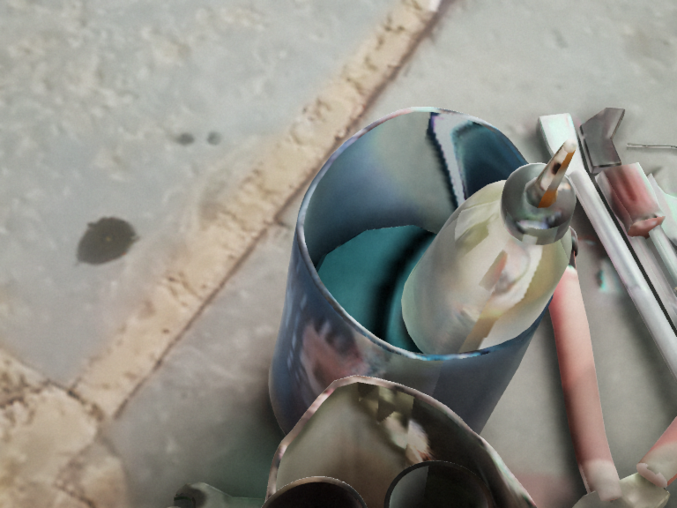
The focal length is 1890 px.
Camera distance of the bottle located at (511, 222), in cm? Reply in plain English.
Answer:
64.0 centimeters or so.
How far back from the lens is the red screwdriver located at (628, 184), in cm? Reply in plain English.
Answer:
The depth is 85.9 centimeters.
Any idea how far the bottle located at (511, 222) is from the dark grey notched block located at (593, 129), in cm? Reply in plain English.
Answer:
My estimate is 26.6 centimeters.
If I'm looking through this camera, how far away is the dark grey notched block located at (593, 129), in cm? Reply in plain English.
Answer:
89.5 centimeters or so.
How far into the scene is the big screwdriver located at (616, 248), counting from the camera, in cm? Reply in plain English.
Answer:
Approximately 85.2 centimeters.
